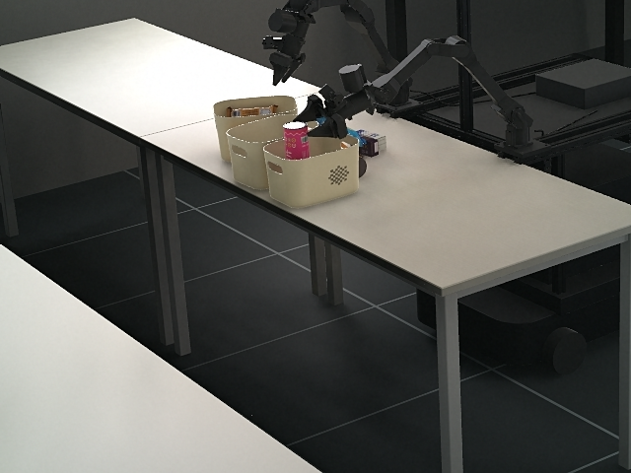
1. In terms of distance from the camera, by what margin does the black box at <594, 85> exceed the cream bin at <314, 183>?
around 0.68 m
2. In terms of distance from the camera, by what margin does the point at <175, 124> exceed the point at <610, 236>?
around 1.06 m
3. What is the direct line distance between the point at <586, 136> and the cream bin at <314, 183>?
around 0.89 m
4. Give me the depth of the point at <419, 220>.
around 4.34 m
